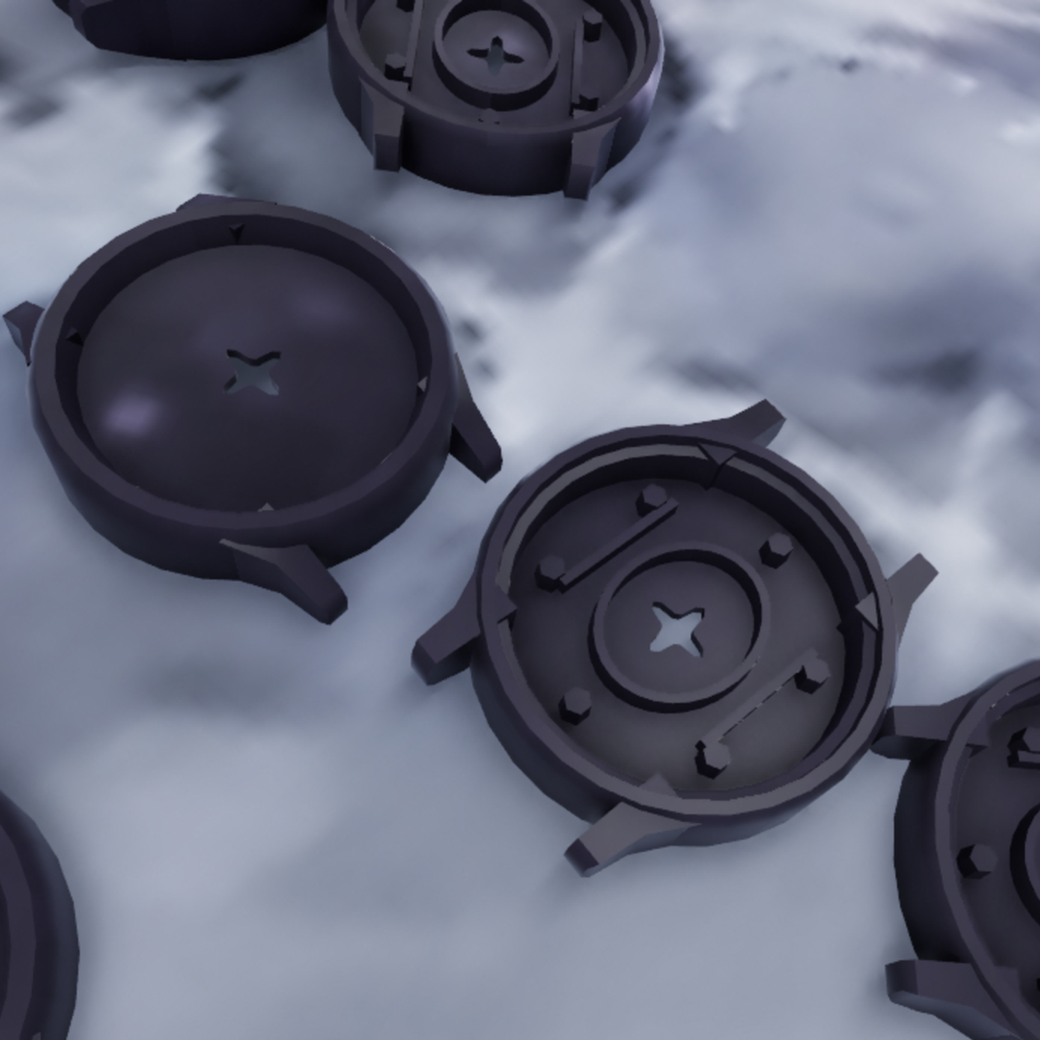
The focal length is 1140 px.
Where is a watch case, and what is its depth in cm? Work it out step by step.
Pixel: (811, 611)
Edge pixels: (545, 459), (818, 797)
Size in the image = √((818 − 545)² + (797 − 459)²) = 434 px
Real size ≈ 4.8 cm
Distance = focal length × real size ÷ size in the image = 1140 × 4.8 ÷ 434 = 12.6 cm
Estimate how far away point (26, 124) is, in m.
0.15
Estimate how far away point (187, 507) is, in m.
0.12
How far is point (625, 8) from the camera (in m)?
0.17
